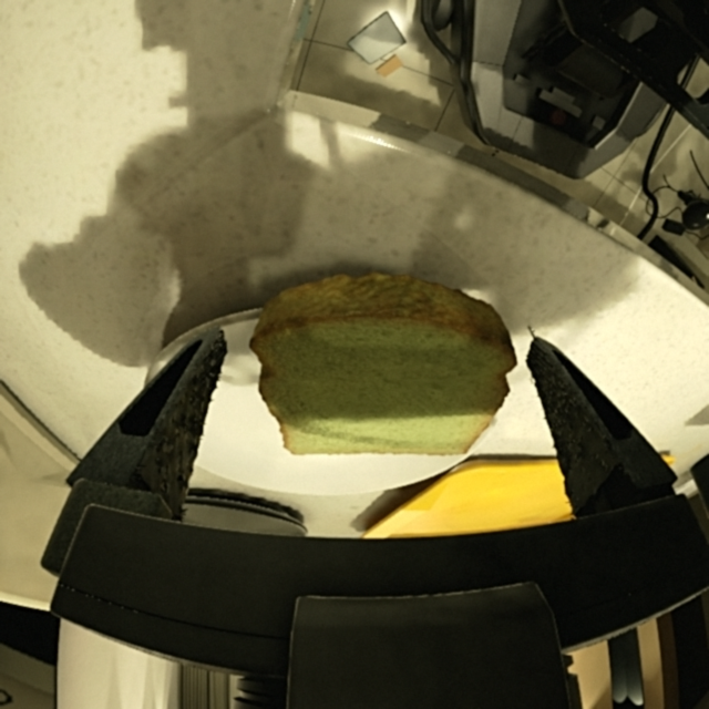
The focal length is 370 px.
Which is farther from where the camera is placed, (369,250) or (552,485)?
(552,485)

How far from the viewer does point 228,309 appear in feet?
0.500

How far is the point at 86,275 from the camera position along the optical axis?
130 millimetres

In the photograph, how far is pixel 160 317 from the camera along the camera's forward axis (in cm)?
15.3

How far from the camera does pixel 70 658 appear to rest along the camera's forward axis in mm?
725

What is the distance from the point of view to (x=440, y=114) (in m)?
0.787

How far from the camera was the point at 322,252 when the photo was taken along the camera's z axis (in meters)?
0.132

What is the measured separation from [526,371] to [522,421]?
65 millimetres

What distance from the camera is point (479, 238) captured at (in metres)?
0.128

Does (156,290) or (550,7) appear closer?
(156,290)

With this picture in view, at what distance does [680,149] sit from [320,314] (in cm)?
143.9

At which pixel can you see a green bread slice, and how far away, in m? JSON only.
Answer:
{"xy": [351, 384], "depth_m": 0.136}

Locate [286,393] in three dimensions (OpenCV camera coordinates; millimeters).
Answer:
(-27, 16, 143)

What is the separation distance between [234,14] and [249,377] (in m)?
0.155

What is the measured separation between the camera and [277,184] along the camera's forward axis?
110 mm

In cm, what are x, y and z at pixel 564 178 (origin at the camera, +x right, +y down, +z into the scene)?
(63.8, -53.3, 90.5)

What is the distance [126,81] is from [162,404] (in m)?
0.099

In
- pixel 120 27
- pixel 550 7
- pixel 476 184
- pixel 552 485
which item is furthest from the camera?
pixel 550 7
